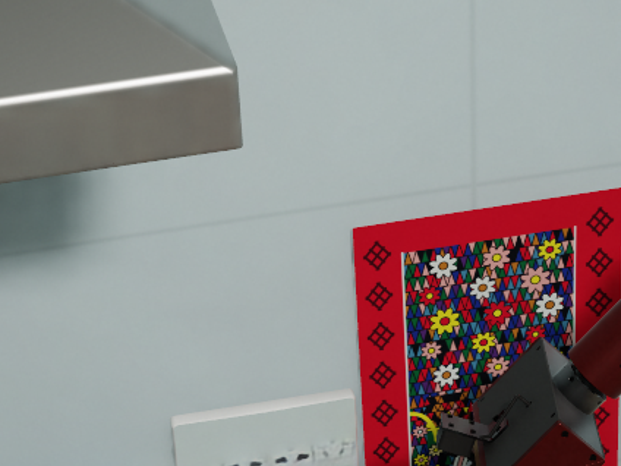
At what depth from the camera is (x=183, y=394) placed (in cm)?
192.8

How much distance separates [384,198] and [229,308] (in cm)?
15.5

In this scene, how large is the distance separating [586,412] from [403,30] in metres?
0.346

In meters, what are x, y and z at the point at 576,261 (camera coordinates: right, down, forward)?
(0.218, 0.024, 1.930)

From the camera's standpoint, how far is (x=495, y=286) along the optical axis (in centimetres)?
192.7

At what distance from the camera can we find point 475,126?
185.1 centimetres

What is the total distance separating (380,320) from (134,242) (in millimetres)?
220

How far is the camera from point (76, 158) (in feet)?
4.138

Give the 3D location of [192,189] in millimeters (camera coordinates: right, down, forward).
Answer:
(-92, -34, 1829)

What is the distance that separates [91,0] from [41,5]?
1.06 inches

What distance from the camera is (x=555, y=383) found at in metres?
1.627

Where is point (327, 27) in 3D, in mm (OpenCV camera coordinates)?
(13, -155, 1778)

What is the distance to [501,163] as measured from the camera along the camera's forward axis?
1874 mm

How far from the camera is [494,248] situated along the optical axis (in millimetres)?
1907

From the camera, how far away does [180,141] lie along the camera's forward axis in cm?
126.9

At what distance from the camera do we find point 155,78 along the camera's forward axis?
1248 mm
